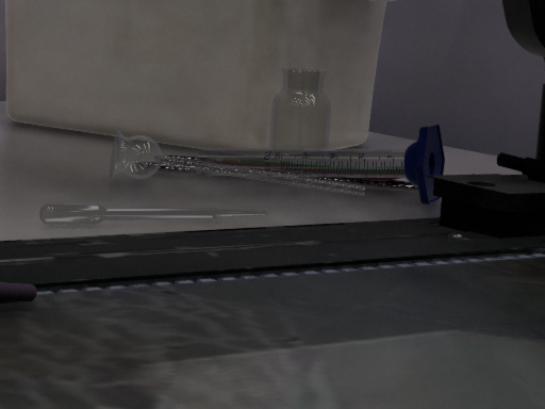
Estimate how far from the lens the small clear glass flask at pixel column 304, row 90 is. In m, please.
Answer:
1.174 m
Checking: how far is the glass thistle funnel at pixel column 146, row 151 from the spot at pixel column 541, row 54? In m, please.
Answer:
0.269 m
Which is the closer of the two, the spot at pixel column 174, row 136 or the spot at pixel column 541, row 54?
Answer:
the spot at pixel column 541, row 54
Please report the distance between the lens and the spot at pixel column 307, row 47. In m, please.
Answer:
1.260 m
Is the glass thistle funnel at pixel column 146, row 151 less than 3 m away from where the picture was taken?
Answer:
yes
